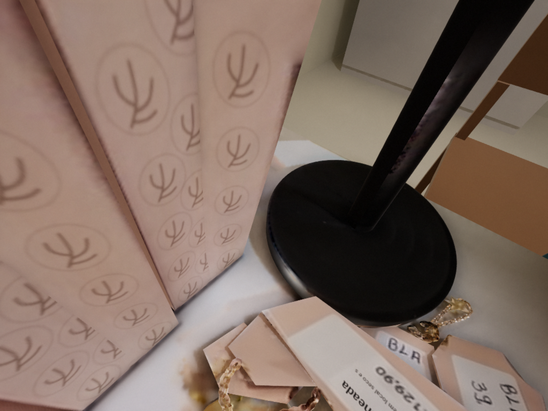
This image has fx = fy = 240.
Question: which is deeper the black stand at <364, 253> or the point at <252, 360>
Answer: the black stand at <364, 253>

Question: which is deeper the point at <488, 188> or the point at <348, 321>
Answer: the point at <488, 188>

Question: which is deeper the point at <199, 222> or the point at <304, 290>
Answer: the point at <304, 290>

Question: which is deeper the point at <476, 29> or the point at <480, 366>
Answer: the point at <480, 366>

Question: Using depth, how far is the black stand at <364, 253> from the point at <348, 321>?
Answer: roughly 1.6 in

